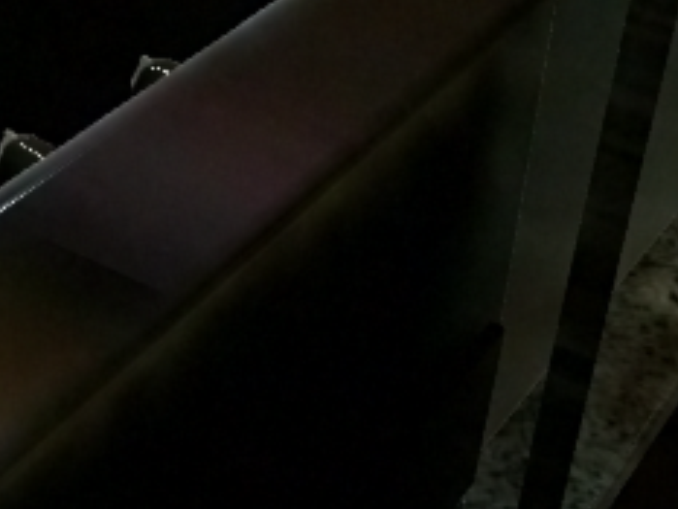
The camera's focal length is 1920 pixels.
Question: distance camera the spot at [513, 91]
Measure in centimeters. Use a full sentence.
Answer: The spot at [513, 91] has a depth from the camera of 58.4 centimeters.

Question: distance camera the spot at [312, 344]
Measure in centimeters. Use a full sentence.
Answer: The spot at [312, 344] has a depth from the camera of 50.2 centimeters.

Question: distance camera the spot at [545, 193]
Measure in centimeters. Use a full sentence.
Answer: The spot at [545, 193] has a depth from the camera of 86.4 centimeters.

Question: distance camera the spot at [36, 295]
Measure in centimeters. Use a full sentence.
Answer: The spot at [36, 295] has a depth from the camera of 40.9 centimeters.

